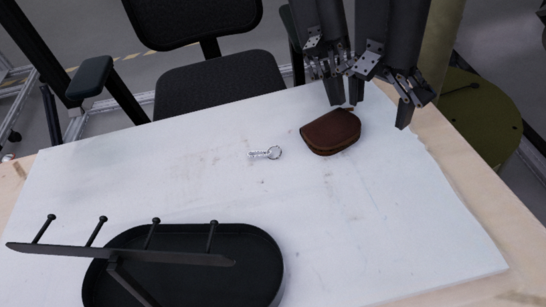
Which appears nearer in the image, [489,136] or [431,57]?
[431,57]

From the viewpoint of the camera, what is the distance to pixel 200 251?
0.513 meters

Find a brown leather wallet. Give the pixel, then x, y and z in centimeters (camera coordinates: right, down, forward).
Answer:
(322, 131), at (9.3, -4.2, 62.1)

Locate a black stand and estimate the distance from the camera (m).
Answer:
(150, 286), 0.486 m

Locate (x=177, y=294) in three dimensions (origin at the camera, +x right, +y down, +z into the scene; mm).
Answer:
(-138, 204, 471)

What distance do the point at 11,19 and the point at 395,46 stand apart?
1.804 metres

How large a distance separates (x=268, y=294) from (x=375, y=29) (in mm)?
384

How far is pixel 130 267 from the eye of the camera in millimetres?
512

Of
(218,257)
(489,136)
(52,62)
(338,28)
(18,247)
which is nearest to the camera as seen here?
(218,257)

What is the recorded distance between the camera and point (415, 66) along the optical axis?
444 mm

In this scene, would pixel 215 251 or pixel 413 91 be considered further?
pixel 215 251

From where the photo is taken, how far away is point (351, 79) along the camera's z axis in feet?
1.719

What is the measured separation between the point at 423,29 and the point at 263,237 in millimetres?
364

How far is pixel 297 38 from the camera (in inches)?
31.79

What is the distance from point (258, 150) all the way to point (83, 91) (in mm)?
486

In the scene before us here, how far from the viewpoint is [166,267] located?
50.3 cm

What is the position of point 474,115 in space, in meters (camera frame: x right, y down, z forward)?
(0.629, -0.119, 1.020)

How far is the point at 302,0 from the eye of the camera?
1.890 ft

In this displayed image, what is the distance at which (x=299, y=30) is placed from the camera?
60.6 cm
